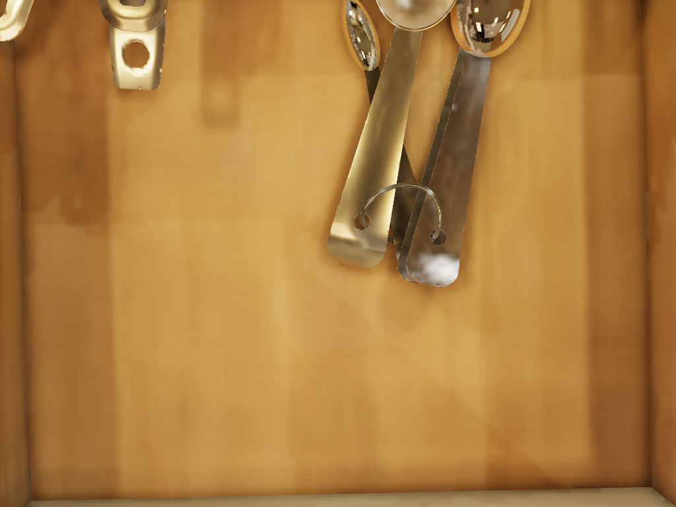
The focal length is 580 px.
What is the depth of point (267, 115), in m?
0.223
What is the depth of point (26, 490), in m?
0.224
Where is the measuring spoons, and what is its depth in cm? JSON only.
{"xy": [383, 190], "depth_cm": 20.8}
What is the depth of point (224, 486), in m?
0.226
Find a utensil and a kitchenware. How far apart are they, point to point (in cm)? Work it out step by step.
Utensil: at (152, 17), depth: about 17.9 cm
Kitchenware: at (156, 45), depth: about 18.2 cm
Offset across the image: about 0.8 cm
Depth offset = 18.2 - 17.9 = 0.3 cm
Distance = sqrt(offset across the image^2 + depth offset^2) = sqrt(0.8^2 + 0.3^2) = 0.9 cm
